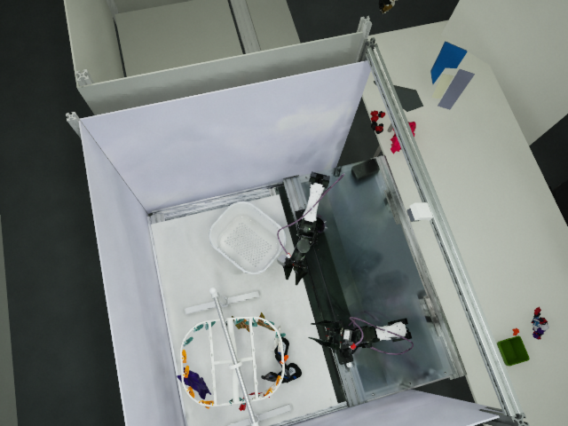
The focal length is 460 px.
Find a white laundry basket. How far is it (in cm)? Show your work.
Pixel: (247, 241)
Edges: (221, 215), (274, 259)
Size in pixels = √((274 − 221)² + (259 − 215)²) = 69 px
Real size ≈ 35.0 cm
Distance = focal length × real size ÷ size in pixels = 460 × 35.0 ÷ 69 = 233.3 cm
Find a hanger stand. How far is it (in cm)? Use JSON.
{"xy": [216, 303], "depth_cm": 174.7}
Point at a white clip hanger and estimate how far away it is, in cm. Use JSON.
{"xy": [235, 386], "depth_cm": 176.3}
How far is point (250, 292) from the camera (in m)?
2.320
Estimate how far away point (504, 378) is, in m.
1.295
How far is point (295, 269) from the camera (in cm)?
203.8
